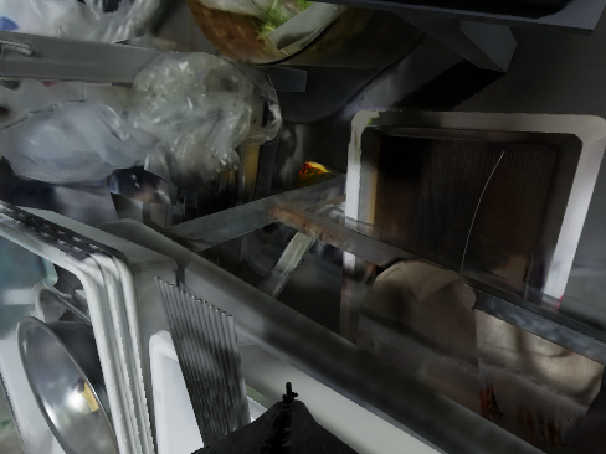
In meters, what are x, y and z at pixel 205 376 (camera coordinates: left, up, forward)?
(0.049, -0.075, 0.177)

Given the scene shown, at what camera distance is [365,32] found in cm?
47.2

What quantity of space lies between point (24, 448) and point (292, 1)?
725mm

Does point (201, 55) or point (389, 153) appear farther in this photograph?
point (389, 153)

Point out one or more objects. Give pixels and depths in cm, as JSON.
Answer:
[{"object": "tray", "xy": [576, 178], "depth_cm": 43.1}, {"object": "metal skewers", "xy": [229, 416], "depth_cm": 18.2}]

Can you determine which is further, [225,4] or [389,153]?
[389,153]

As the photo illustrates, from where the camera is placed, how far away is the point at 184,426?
0.241 metres

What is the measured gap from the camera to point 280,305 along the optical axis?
0.842 ft

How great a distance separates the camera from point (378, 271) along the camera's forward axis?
0.707 metres

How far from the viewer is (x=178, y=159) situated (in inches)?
21.31

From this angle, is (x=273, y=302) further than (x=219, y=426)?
Yes

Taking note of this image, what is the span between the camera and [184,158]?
0.541m

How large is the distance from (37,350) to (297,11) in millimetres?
580

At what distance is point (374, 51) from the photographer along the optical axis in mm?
558

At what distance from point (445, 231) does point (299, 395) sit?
0.489 metres

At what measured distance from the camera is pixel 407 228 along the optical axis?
2.123 ft

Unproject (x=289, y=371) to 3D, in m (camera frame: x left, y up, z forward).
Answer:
(0.008, -0.093, 0.224)

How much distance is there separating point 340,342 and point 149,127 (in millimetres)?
416
